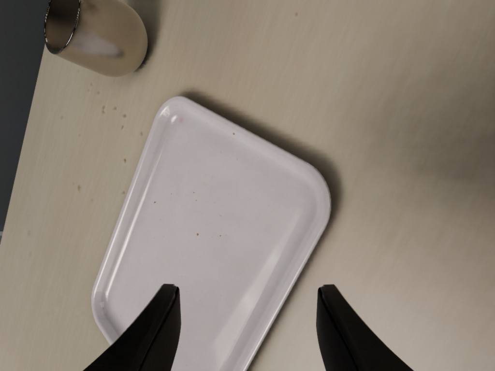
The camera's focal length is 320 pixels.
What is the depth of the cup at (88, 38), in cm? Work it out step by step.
True span ≈ 9.5 cm
Edges: (44, 38), (147, 38)
Span in the image = 147 - 44 = 103 px
Distance = focal length × true span / span in the image = 320 × 9.5 / 103 = 29.5 cm
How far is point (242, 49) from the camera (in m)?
0.26
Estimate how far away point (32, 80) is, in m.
0.73
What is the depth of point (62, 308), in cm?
41.7
